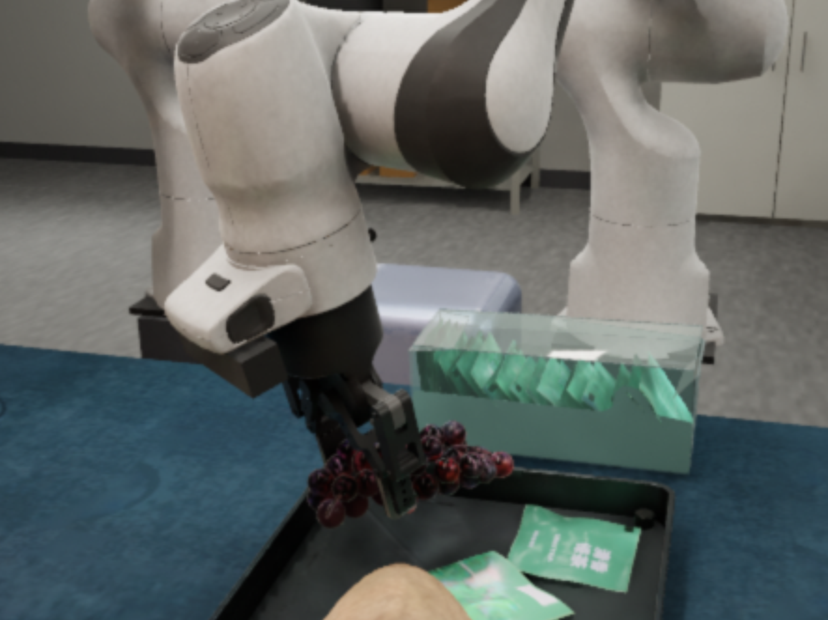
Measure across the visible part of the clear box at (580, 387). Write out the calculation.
Physical span ≈ 24.1 cm
Edges: (409, 368), (696, 400)
Span in the image = √((696 − 409)² + (400 − 368)²) = 289 px
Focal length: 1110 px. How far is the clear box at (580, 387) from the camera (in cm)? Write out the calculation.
Distance from the camera = focal length × physical span ÷ span in the image = 1110 × 24.1 ÷ 289 = 92.6 cm
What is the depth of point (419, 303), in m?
1.27
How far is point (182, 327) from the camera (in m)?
0.66
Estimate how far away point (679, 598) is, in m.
0.77
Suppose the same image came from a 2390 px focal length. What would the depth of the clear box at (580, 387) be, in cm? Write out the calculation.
Distance from the camera = focal length × physical span ÷ span in the image = 2390 × 24.1 ÷ 289 = 199.3 cm
